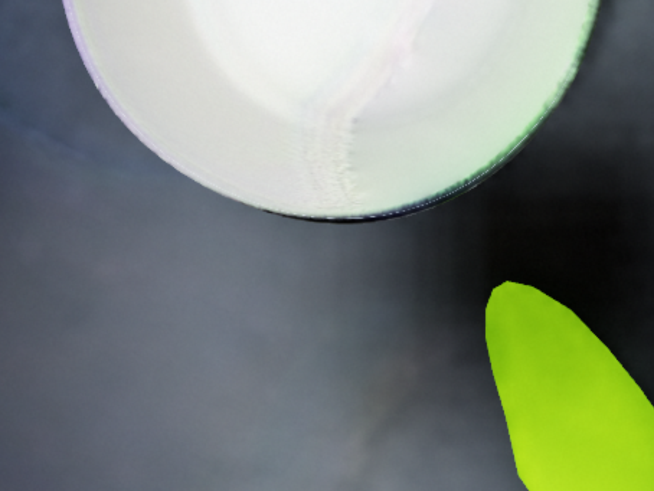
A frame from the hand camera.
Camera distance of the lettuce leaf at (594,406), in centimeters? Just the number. 36.6
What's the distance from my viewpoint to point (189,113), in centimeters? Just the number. 33.9
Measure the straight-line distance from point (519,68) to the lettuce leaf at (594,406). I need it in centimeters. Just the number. 8.4
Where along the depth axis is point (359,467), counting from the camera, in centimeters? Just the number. 38.2
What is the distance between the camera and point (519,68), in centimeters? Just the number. 34.4
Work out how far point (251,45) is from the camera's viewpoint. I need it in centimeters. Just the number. 36.7
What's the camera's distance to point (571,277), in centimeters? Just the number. 36.7
